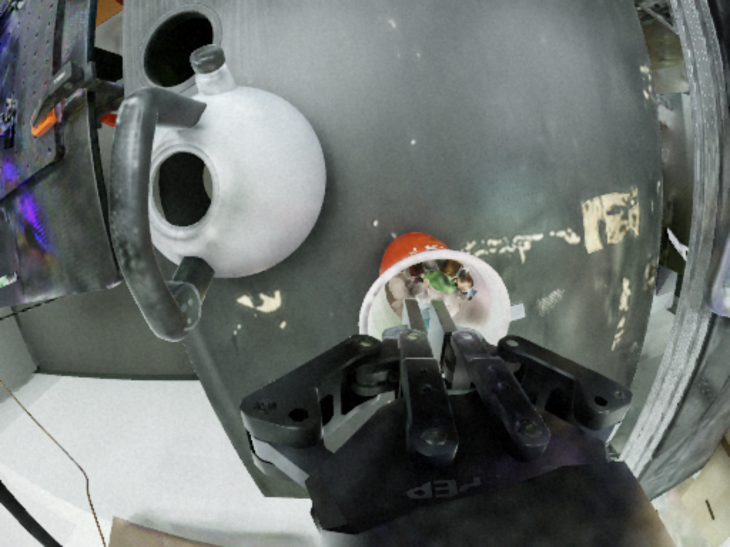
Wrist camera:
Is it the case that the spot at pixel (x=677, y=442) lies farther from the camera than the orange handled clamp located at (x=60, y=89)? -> Yes
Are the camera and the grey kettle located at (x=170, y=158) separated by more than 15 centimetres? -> Yes
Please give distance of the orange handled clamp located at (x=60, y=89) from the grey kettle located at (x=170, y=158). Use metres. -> 0.137 metres
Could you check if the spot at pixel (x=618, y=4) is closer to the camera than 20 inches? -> Yes
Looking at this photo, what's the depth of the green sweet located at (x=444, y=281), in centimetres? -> 18.1 centimetres
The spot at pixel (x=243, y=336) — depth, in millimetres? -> 276 millimetres
